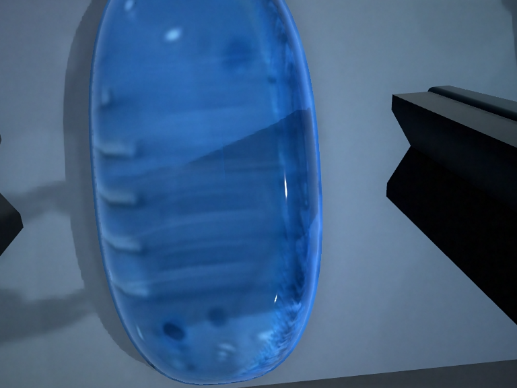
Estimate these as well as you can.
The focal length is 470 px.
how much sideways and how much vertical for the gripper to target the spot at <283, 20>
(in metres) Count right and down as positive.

0.020, -0.026

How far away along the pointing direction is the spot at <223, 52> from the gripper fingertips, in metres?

0.007

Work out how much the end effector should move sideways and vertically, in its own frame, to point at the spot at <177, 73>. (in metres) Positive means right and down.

-0.005, -0.015

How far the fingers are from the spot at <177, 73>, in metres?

0.017

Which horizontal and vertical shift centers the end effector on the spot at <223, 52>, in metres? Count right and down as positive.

0.005, -0.020

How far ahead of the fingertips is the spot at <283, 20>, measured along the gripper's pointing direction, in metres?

0.014

